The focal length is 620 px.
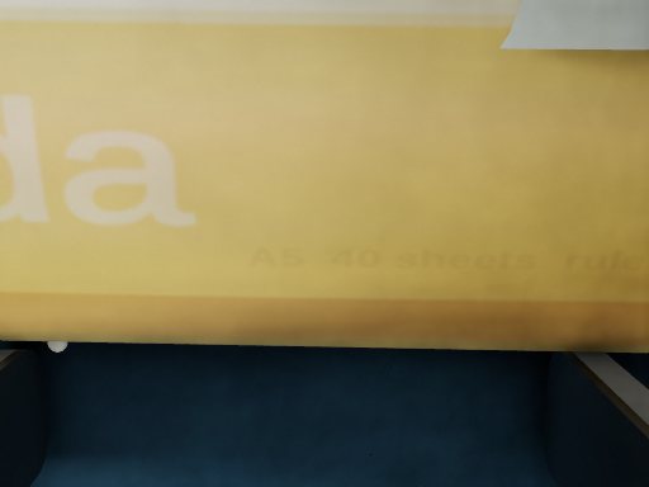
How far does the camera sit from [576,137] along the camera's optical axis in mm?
83

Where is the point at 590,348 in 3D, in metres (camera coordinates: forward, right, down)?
(0.097, 0.042, 0.016)

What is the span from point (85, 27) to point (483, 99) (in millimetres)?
52

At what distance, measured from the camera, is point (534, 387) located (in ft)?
0.344

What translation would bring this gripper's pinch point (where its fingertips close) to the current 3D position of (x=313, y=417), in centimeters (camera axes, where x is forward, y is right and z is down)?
(-0.4, 0.3, 0.4)

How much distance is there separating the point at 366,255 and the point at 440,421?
0.036 meters

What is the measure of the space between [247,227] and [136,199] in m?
0.016

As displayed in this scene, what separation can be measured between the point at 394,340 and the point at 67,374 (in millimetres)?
55

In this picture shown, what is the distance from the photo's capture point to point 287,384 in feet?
0.344

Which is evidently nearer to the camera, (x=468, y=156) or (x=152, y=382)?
(x=468, y=156)

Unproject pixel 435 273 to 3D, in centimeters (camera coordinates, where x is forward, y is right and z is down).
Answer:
(9.0, 1.6, 0.4)

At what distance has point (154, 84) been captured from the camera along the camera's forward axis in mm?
80

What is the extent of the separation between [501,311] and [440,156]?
0.027 meters

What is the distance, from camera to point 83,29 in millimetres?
79

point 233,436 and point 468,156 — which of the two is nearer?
point 468,156

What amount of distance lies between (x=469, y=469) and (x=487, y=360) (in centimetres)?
2.0

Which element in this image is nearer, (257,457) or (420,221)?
(420,221)

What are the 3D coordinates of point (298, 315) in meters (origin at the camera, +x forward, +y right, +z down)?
(0.094, -0.004, 0.011)

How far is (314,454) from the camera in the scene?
108mm

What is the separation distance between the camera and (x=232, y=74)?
0.080 metres

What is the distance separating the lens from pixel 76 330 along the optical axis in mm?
96

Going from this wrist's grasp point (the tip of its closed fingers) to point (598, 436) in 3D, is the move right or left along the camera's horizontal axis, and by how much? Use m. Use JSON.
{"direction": "right", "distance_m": 0.043}

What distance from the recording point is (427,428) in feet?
0.350

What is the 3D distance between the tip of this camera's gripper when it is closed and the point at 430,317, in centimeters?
3.0
